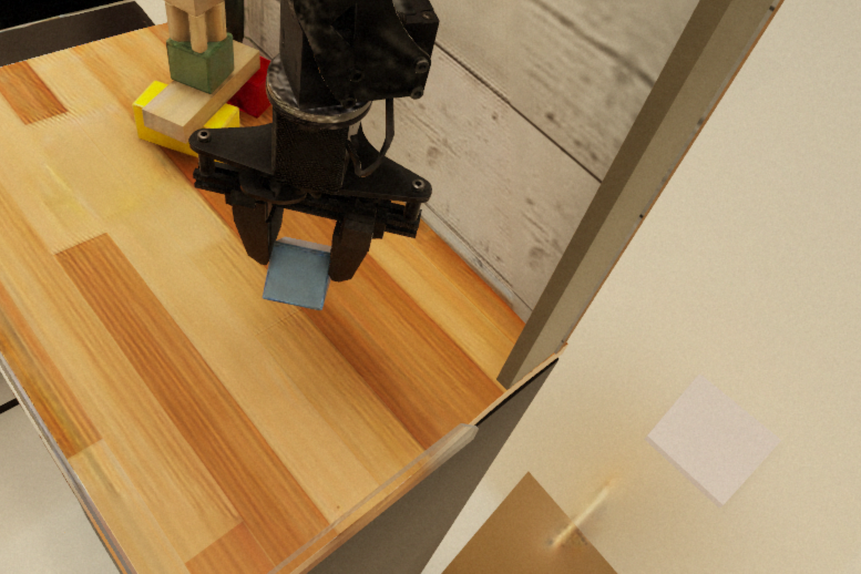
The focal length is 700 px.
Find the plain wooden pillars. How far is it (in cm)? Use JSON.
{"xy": [177, 18], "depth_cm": 40.5}
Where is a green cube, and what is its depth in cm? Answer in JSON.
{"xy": [193, 63], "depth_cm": 42.1}
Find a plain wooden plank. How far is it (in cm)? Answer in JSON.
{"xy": [191, 105], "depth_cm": 42.7}
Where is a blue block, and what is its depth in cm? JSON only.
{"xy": [300, 274], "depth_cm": 33.6}
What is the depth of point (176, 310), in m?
0.39
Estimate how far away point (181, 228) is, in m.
0.42
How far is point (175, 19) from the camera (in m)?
0.41
